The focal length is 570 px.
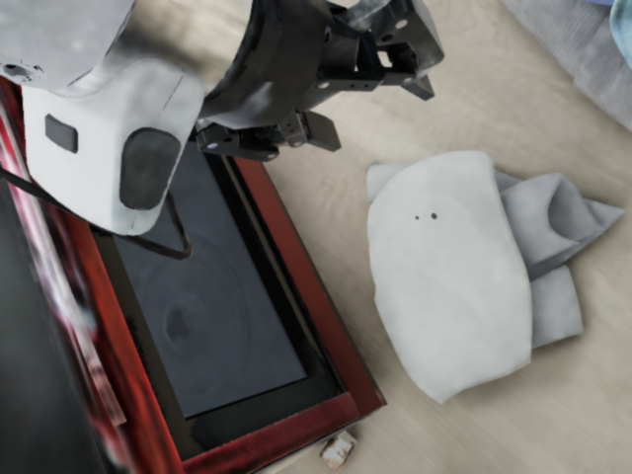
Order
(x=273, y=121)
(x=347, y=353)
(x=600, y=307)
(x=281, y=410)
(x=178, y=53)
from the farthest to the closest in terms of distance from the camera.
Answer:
(x=347, y=353) → (x=600, y=307) → (x=281, y=410) → (x=273, y=121) → (x=178, y=53)

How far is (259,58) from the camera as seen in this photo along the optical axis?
222mm

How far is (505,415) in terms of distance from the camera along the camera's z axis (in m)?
0.478

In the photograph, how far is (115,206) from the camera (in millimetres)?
204

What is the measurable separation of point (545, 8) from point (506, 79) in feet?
0.215

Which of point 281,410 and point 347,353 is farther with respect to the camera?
point 347,353

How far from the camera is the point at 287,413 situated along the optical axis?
414 millimetres

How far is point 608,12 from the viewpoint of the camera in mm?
411

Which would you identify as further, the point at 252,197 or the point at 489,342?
the point at 252,197

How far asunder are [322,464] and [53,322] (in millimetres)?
339

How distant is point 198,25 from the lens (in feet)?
0.614

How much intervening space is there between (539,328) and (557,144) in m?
0.148

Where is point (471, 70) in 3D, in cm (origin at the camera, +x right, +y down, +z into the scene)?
(13.6, -14.6, 50.0)

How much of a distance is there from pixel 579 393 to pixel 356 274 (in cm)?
21.9

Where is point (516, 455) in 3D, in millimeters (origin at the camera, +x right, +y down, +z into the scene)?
(166, 181, 472)

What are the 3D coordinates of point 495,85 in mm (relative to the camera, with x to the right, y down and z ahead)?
(154, -130, 488)

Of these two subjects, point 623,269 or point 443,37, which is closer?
point 623,269

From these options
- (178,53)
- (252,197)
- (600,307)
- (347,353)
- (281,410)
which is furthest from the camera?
(252,197)

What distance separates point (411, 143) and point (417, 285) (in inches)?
5.84

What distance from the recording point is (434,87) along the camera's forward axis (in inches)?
20.43

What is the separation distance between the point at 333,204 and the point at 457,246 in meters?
0.171

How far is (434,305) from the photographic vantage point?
0.449 metres

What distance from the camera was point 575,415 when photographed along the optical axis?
0.448 metres
